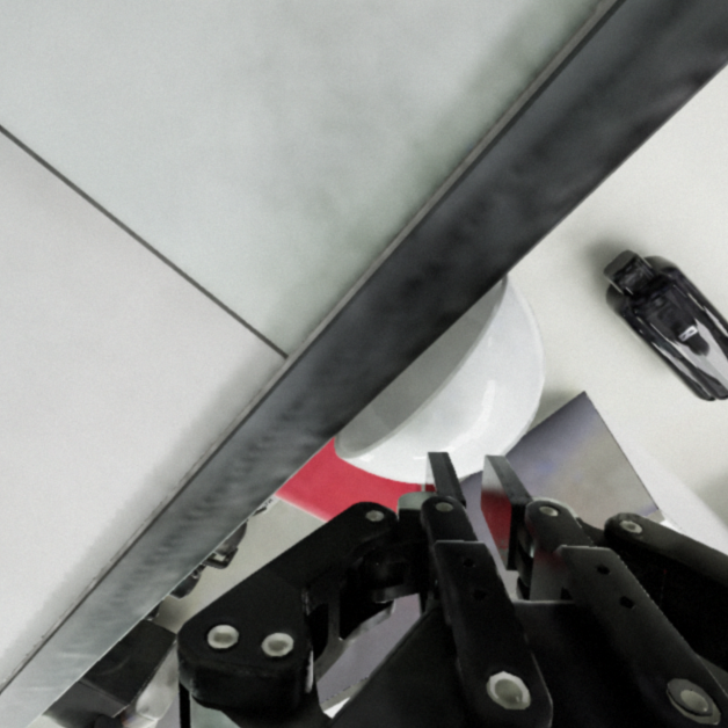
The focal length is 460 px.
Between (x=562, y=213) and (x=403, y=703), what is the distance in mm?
164

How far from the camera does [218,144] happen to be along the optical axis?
0.19 metres

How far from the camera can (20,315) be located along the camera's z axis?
234 millimetres

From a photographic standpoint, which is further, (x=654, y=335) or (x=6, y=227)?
(x=654, y=335)

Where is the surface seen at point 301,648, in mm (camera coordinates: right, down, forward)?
(-10, 47, 75)

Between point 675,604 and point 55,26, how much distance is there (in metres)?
0.28

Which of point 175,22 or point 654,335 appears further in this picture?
point 654,335

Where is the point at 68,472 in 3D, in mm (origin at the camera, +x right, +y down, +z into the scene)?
(-180, 66, 278)

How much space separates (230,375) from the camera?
0.23m

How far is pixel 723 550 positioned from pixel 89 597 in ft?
2.78

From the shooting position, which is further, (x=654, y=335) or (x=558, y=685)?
(x=654, y=335)

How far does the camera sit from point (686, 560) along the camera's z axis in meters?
0.10

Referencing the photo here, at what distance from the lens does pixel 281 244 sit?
0.20 meters

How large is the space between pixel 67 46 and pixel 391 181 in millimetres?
136

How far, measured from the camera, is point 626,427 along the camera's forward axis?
2.911 ft

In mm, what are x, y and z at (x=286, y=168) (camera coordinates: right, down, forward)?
(-32, -80, 187)

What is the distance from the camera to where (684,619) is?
0.11 meters

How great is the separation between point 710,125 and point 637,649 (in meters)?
0.84

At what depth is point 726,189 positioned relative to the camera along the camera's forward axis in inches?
27.30

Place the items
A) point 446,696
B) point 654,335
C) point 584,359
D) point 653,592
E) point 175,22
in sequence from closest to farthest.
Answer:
point 446,696
point 653,592
point 175,22
point 654,335
point 584,359

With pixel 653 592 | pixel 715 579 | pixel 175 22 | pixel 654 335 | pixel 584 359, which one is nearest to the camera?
pixel 715 579

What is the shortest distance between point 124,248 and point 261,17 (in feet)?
0.37

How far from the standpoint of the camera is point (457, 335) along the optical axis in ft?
0.87
